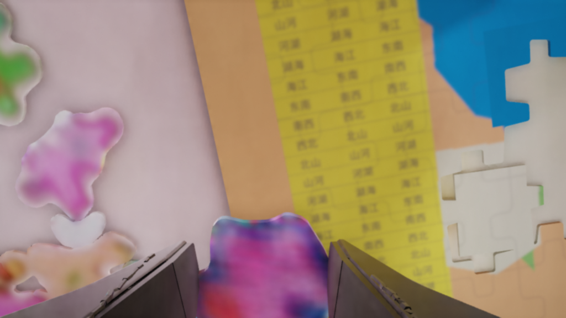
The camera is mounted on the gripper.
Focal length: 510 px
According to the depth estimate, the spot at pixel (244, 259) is 10.1 centimetres from the camera.
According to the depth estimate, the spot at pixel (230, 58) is 13.4 centimetres from the camera.
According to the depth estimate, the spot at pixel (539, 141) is 14.2 centimetres from the camera.
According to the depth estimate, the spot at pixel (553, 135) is 14.1 centimetres from the camera.
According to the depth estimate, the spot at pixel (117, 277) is 6.5 centimetres from the camera.
